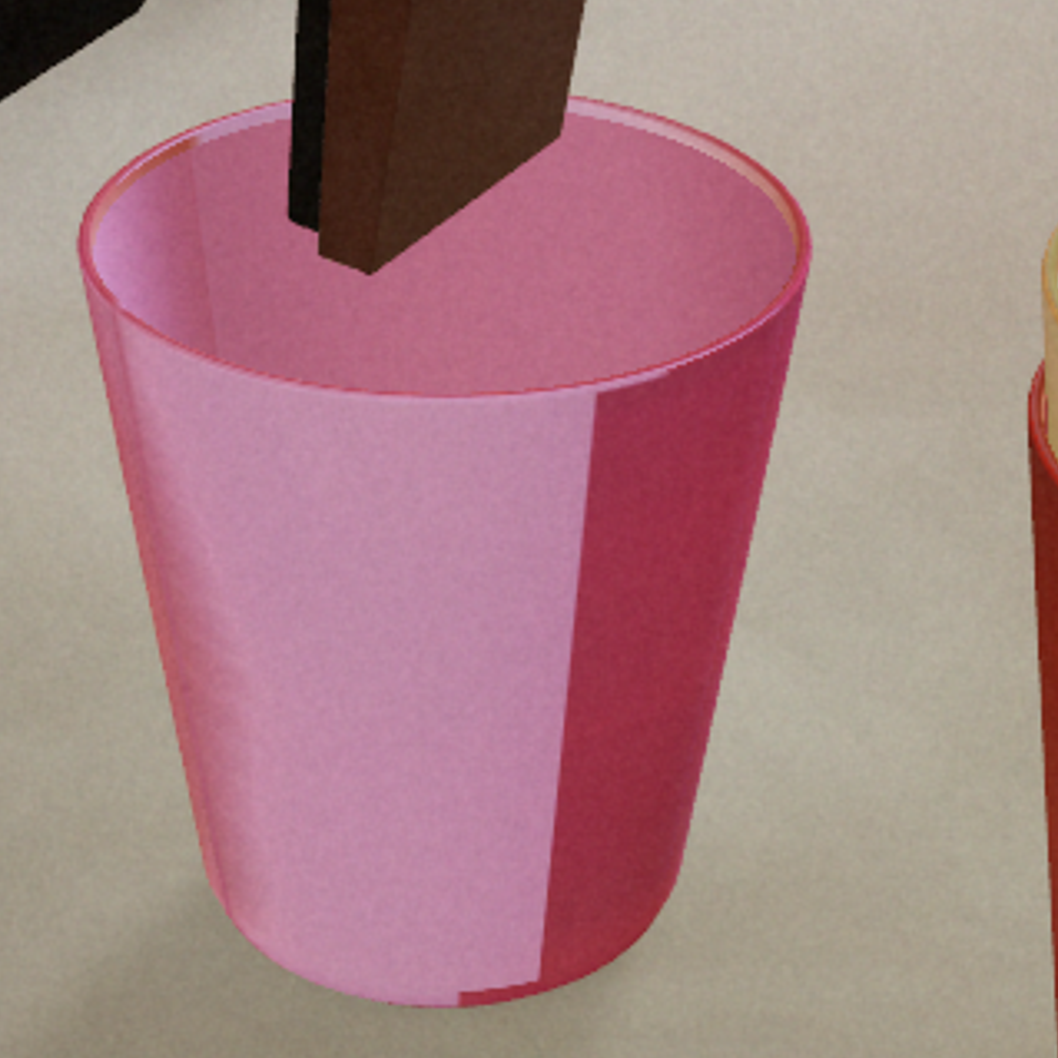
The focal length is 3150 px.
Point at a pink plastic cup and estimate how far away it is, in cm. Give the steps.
Position in the image: (426, 611)
Edge pixels: (139, 556), (748, 549)
Apparent span = √((748 − 139)² + (556 − 549)²) = 609 px
True span ≈ 6.3 cm
Depth = focal length × true span ÷ apparent span = 3150 × 6.3 ÷ 609 = 32.6 cm
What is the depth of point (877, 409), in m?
0.468
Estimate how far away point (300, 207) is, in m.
0.213
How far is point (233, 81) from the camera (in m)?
0.578
